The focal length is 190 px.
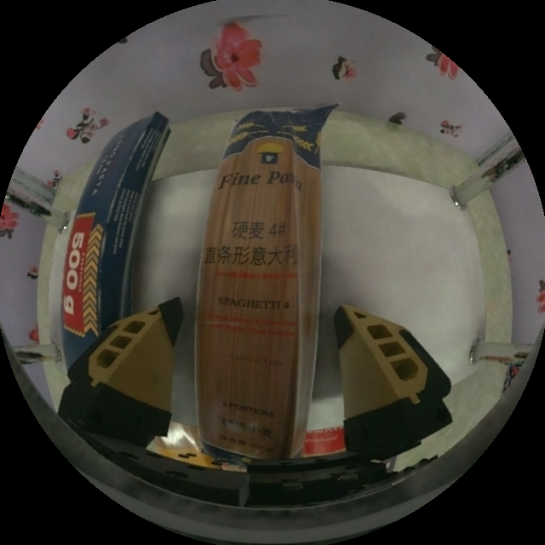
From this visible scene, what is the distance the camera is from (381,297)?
0.367ft

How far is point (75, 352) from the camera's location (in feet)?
0.240

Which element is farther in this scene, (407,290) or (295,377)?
(407,290)

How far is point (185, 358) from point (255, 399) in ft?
0.185

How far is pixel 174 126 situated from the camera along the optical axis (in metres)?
0.236

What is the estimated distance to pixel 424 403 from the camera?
0.036 m

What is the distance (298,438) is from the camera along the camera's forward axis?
81 millimetres

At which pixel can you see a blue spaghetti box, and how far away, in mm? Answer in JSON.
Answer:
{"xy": [89, 263], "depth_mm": 81}

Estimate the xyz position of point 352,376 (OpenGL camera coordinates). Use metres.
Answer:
(0.038, -0.050, -0.077)

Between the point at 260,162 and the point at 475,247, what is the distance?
0.222 metres

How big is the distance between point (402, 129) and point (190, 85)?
37.3cm

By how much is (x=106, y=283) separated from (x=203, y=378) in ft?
0.258

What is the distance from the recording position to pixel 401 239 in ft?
0.387

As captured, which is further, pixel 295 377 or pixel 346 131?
pixel 346 131

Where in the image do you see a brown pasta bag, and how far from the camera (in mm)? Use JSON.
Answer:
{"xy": [253, 284], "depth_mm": 90}

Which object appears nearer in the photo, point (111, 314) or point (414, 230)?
point (111, 314)

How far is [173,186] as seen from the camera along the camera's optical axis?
128 mm

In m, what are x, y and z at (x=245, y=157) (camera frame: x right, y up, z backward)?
(-0.017, 0.073, -0.106)

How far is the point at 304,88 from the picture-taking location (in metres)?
0.194
